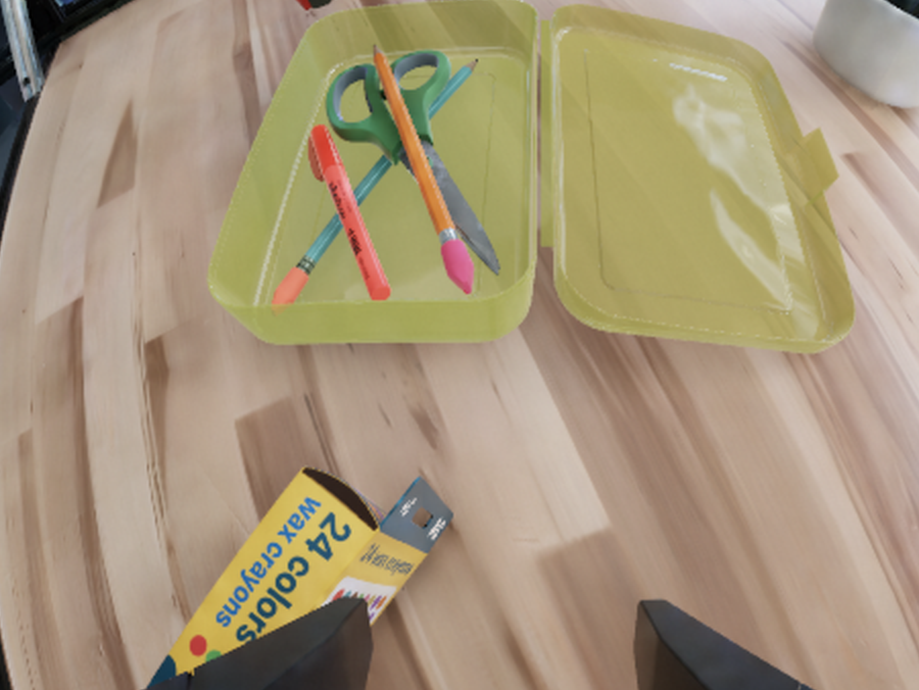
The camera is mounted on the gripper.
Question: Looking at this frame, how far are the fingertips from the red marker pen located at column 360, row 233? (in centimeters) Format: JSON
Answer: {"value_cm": 19.3}

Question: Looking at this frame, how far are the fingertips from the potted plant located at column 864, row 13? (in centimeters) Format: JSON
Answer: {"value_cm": 39.8}

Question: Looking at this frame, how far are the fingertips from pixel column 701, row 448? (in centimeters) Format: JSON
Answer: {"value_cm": 15.6}

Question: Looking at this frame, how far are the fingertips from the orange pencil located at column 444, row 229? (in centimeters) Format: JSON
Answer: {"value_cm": 17.4}

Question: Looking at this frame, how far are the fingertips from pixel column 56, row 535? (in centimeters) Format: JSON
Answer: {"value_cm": 26.0}

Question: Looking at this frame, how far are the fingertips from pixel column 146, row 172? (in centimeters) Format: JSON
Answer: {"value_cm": 36.2}

